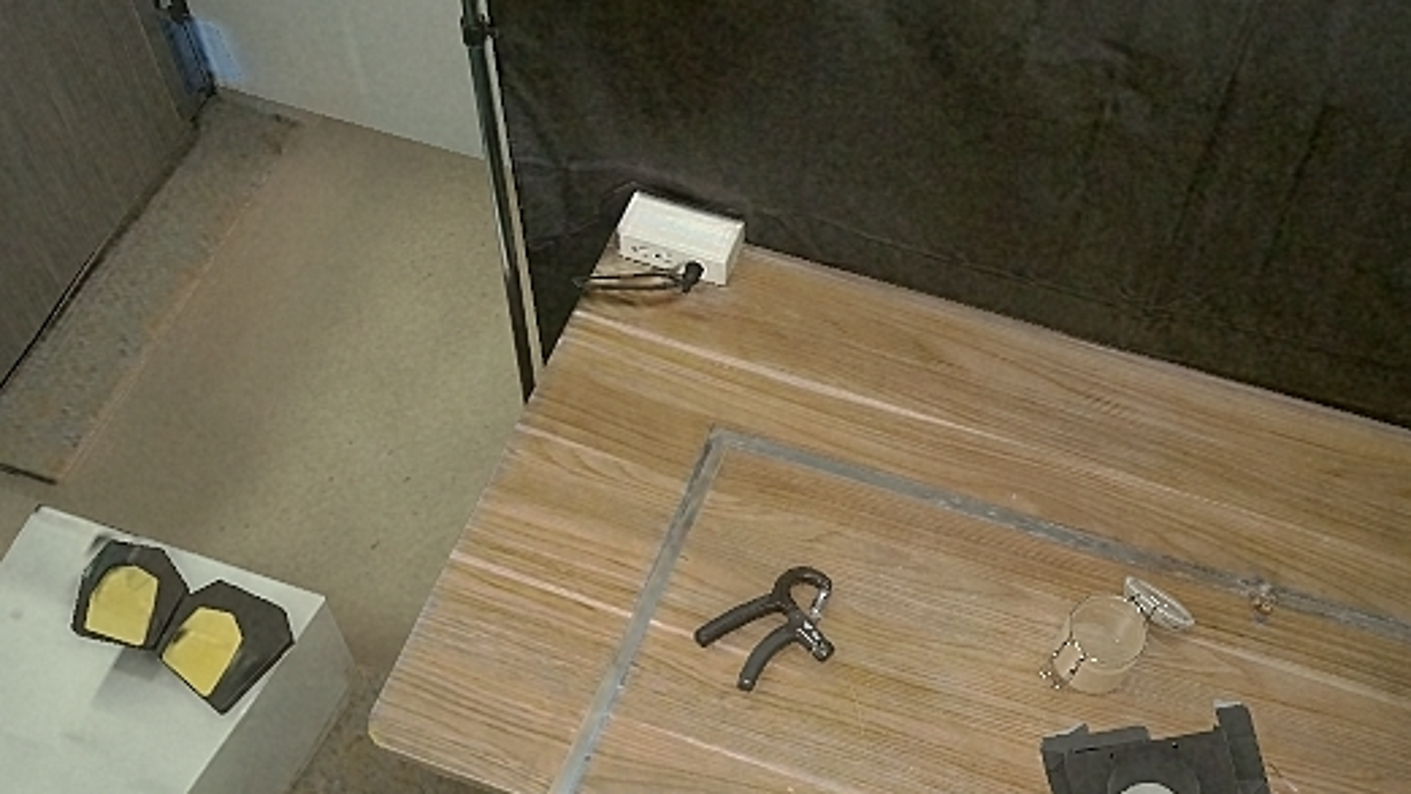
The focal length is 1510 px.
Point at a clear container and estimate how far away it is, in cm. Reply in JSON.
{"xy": [1103, 654], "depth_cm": 156.7}
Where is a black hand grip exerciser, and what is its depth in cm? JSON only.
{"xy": [751, 667], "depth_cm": 153.4}
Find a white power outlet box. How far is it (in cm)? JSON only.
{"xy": [648, 220], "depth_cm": 180.6}
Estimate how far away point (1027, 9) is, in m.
1.458
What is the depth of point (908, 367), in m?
1.758
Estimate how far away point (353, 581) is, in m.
2.568
